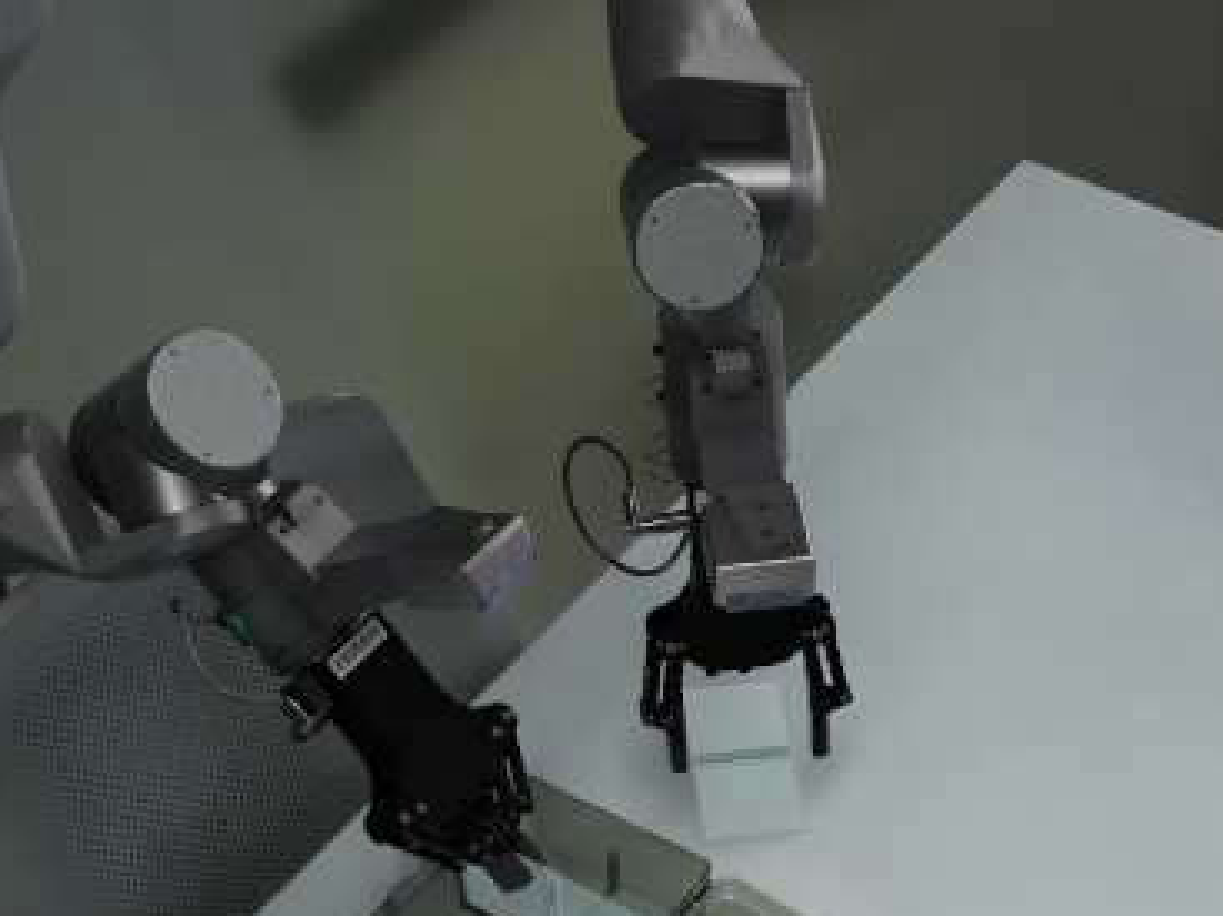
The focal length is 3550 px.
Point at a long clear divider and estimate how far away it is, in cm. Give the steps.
Pixel: (751, 794)
Edge pixels: (693, 768), (792, 750)
Size in pixels = sqrt((792 - 693)^2 + (768 - 750)^2) = 101 px
Actual size ≈ 5.1 cm
Depth = focal length * actual size / size in pixels = 3550 * 5.1 / 101 = 179.3 cm
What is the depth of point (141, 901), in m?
1.713
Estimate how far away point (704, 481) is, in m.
1.628
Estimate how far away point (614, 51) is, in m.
1.641
